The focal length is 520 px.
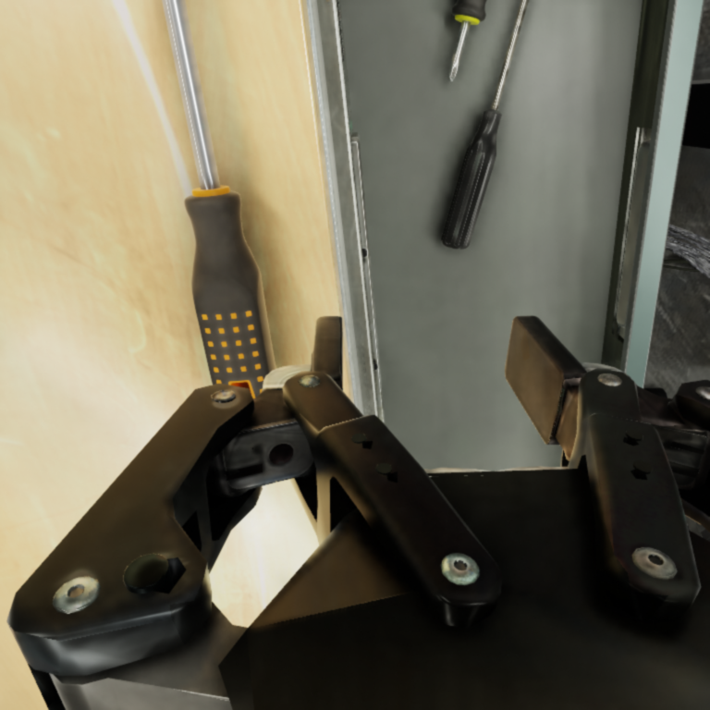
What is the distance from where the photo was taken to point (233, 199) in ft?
0.67

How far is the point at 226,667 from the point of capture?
0.212ft

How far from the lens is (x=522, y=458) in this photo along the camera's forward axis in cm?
53.2

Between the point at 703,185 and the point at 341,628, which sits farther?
the point at 703,185

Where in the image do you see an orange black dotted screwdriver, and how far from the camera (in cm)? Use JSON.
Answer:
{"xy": [236, 287], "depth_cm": 21.1}

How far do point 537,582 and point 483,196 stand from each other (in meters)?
0.37

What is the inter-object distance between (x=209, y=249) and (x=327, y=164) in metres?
0.07

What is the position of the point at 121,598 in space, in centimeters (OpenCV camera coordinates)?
(-3.0, 3.1, 6.6)

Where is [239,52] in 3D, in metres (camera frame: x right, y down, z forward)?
(-0.044, -0.116, 0.198)

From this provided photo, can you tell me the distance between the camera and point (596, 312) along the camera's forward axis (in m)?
0.46

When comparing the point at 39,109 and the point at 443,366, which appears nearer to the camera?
the point at 39,109

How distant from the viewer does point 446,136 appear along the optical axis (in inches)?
15.81

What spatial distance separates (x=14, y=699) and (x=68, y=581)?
0.45 meters

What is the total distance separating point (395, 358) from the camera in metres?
0.49

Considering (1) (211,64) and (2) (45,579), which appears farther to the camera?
(1) (211,64)

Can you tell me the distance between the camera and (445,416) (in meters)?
0.51

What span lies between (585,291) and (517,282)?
6.1 centimetres

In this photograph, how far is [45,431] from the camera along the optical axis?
10.95 inches
